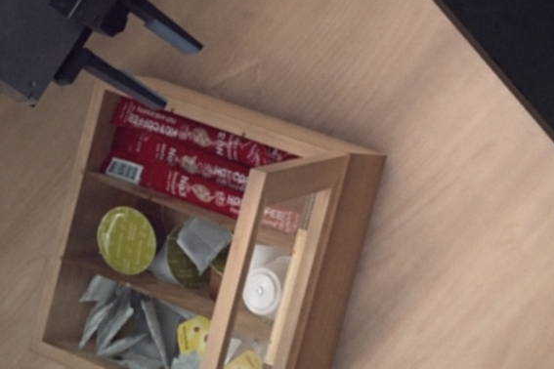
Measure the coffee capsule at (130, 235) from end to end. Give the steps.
Real span ≈ 5.1 cm
Edges: (114, 269), (143, 210)
Span in pixels = √((143 - 114)² + (269 - 210)²) = 66 px
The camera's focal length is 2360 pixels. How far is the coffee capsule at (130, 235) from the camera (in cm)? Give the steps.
Depth = focal length × real span / span in pixels = 2360 × 5.1 / 66 = 182.4 cm
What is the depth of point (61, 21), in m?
1.625
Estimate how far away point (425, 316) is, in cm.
176.6
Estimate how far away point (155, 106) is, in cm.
166.7
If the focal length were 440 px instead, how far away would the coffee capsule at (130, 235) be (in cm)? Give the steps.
Depth = focal length × real span / span in pixels = 440 × 5.1 / 66 = 34.0 cm
